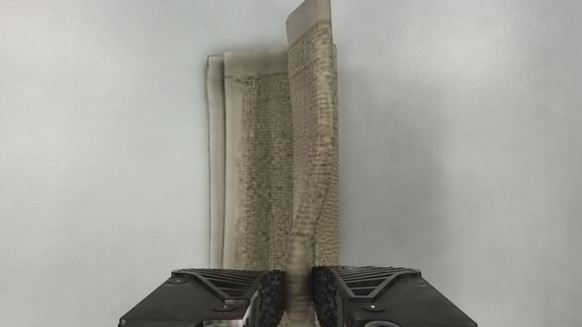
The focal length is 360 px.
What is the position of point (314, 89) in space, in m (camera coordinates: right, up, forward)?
(0.011, 0.033, 0.162)

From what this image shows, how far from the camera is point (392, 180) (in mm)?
253

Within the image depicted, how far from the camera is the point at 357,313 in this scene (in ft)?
0.238

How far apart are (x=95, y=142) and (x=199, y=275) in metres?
0.203

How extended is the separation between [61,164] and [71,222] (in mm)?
42

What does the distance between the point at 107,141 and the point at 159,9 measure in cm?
10.1

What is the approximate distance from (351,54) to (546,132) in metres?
0.147

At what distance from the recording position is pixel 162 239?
0.844ft

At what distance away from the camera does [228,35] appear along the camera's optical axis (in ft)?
0.853

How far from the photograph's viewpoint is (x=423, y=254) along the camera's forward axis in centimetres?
25.1

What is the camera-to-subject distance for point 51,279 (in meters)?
0.259

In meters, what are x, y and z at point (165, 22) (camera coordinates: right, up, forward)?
(-0.089, 0.101, 0.262)

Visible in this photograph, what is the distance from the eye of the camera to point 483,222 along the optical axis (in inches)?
9.87

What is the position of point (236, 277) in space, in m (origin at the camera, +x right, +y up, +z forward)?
(-0.015, -0.031, 0.099)

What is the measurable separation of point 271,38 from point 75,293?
0.743 feet

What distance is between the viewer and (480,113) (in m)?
0.253

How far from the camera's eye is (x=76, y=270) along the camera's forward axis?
25.8cm

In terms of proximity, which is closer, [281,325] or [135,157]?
[281,325]

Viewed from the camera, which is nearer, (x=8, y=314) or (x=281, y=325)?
(x=281, y=325)

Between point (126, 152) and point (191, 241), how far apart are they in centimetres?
7.8
